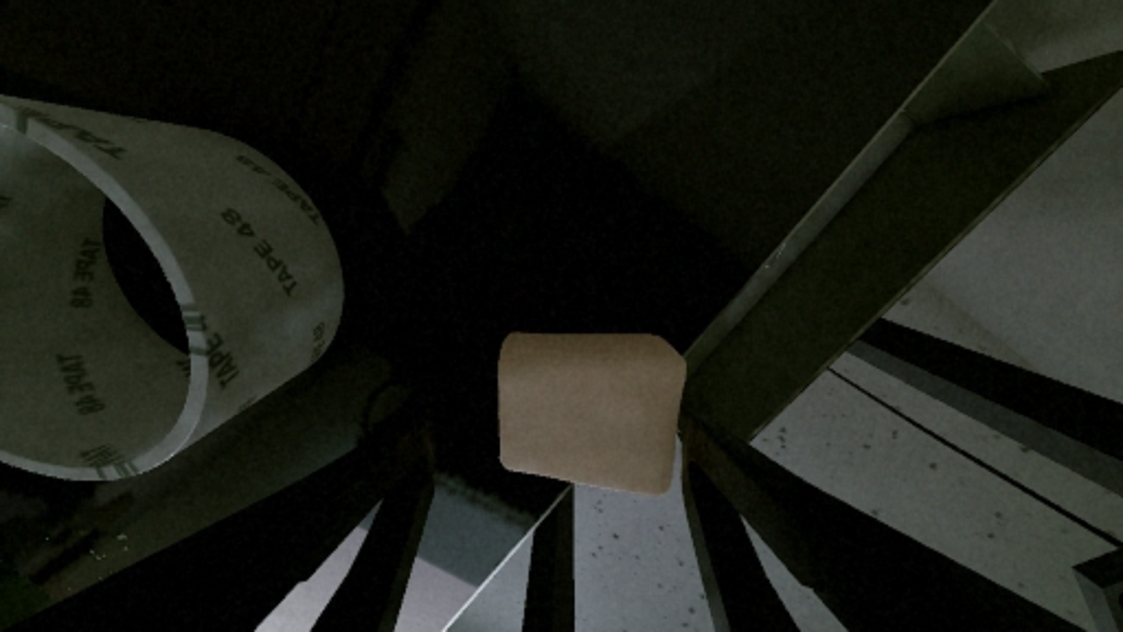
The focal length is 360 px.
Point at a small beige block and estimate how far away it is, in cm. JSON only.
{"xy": [634, 385], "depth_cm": 9.5}
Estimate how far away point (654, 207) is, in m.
0.103
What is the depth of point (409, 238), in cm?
10.7
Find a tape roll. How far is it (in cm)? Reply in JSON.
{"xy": [55, 181], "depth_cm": 9.3}
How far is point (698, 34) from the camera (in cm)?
9.0
